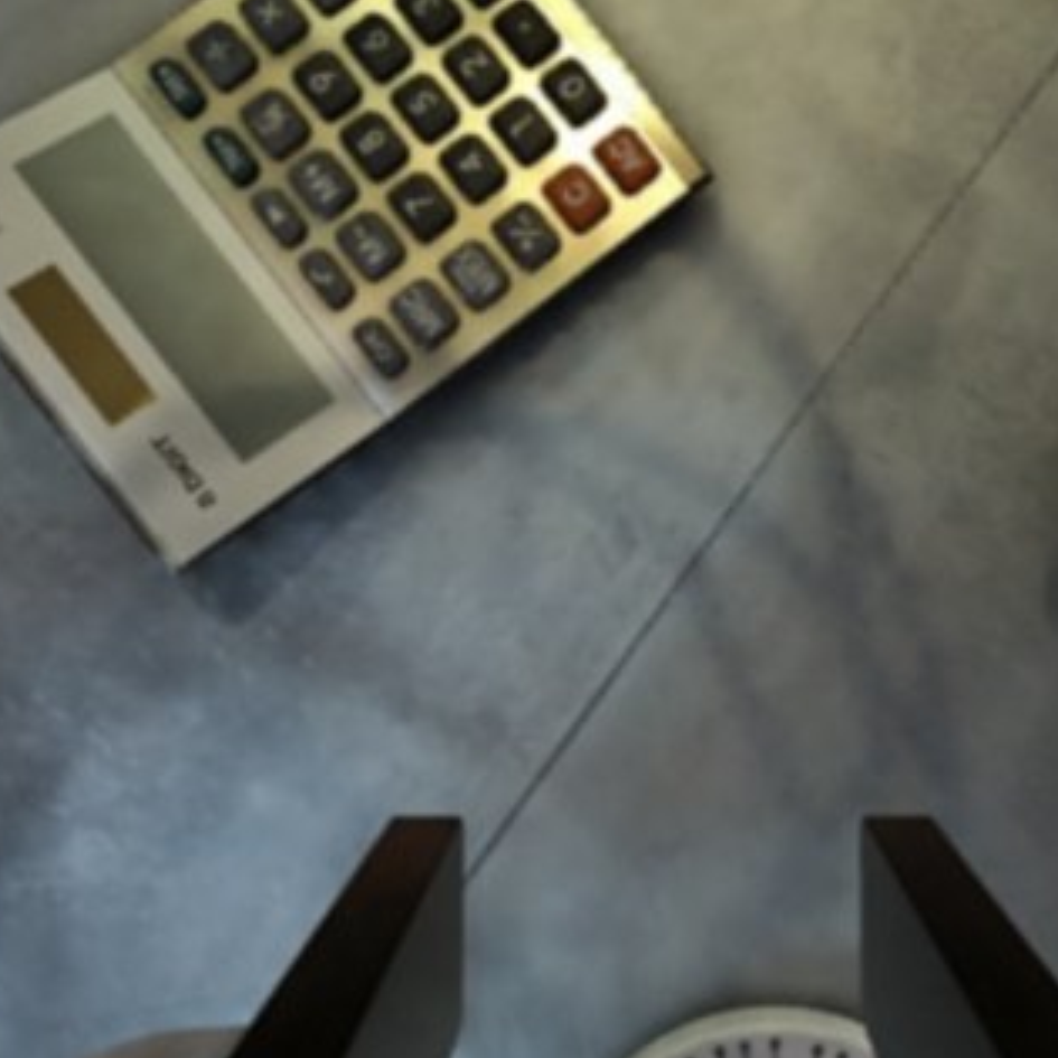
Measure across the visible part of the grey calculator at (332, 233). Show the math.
Physical span ≈ 10.0 cm
Opposite edges: (172, 20), (446, 385)
Span in pixels = √((446 - 172)² + (385 - 20)²) = 456 px
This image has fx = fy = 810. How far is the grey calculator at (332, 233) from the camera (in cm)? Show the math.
Depth = focal length · physical span / span in pixels = 810 · 10.0 / 456 = 17.8 cm
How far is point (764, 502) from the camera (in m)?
0.188
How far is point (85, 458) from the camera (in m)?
0.163
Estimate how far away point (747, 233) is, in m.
0.189
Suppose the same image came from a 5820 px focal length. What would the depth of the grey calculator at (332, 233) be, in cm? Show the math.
Depth = focal length · physical span / span in pixels = 5820 · 10.0 / 456 = 127.6 cm
